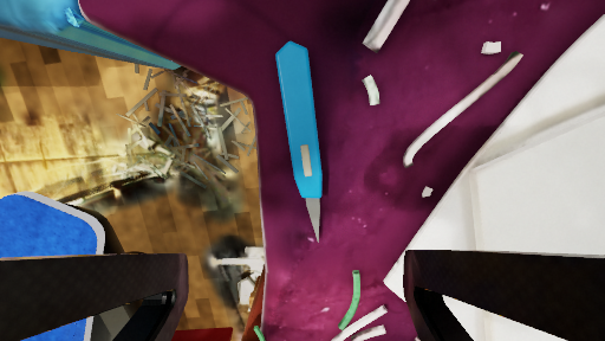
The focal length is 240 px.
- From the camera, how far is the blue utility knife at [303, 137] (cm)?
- The distance from the camera to the blue utility knife at [303, 137] comes out to 20.3 cm.
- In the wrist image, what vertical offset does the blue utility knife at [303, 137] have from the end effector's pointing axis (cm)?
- In the eye-in-hand camera, the up/down gap between the gripper's aim and the blue utility knife at [303, 137] is 5.3 cm up.
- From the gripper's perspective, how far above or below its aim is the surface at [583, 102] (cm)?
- Aligning the fingers with the surface at [583, 102], as seen in the wrist camera, takes a vertical move of 7.5 cm up.
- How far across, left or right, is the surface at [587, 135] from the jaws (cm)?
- Taken left-right from the claw, the surface at [587, 135] is located 19.1 cm to the right.
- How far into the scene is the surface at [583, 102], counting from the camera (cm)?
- The surface at [583, 102] sits 16.7 cm from the camera.
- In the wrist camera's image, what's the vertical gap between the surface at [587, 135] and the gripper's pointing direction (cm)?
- Aligning the fingers with the surface at [587, 135], as seen in the wrist camera, takes a vertical move of 5.1 cm up.
